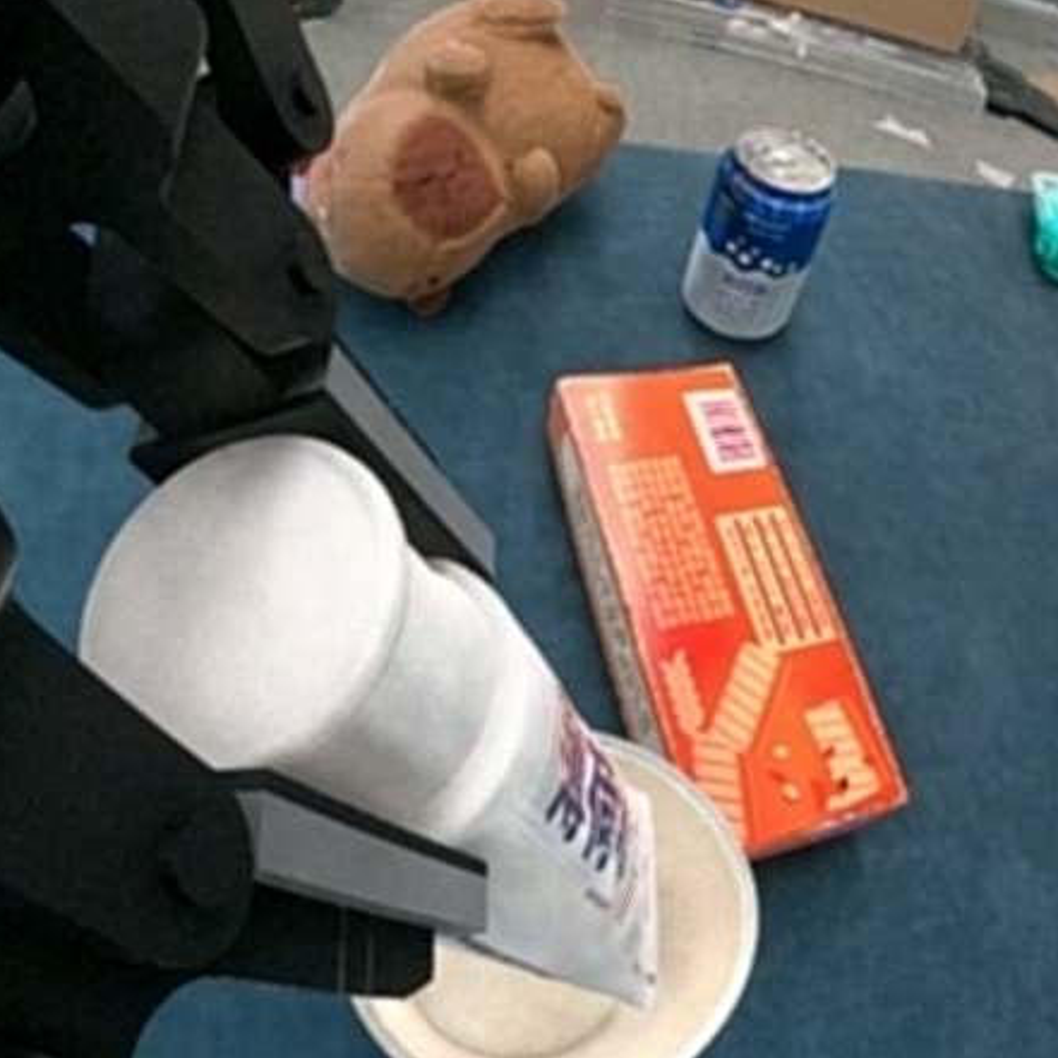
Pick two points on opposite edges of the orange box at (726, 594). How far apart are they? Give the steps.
Actual size: about 9.7 cm
Opposite edges: (602, 642), (815, 561)
Apparent size = sqrt((815 - 602)^2 + (642 - 561)^2) = 228 px
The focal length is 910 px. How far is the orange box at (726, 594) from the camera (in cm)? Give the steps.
Depth = focal length * actual size / apparent size = 910 * 9.7 / 228 = 38.7 cm
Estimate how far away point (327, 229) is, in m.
0.444
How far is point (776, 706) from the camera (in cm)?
32.1
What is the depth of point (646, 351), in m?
0.499
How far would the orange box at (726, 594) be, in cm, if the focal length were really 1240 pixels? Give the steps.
Depth = focal length * actual size / apparent size = 1240 * 9.7 / 228 = 52.8 cm
